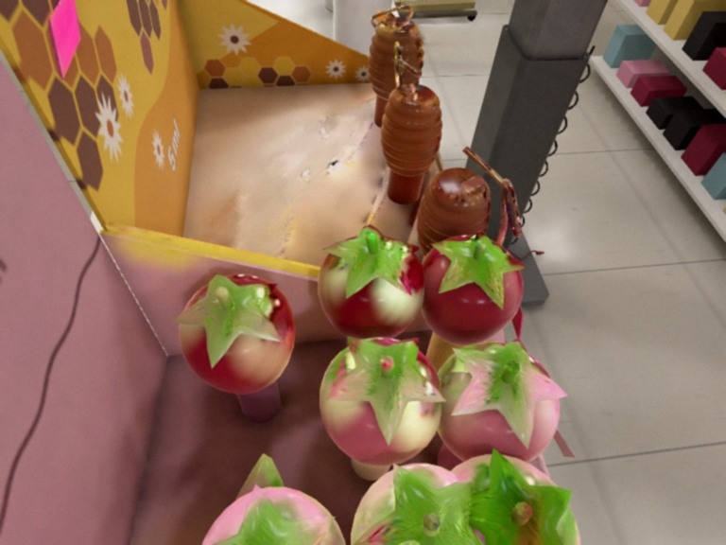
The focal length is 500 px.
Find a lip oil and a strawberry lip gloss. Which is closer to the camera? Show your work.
Lip oil: at (417, 150), depth ≈ 22.6 cm
Strawberry lip gloss: at (245, 320), depth ≈ 13.8 cm
Depths: 13.8 < 22.6
Closer: strawberry lip gloss
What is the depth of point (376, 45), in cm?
25.9
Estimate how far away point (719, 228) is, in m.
1.786
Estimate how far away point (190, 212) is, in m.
0.251
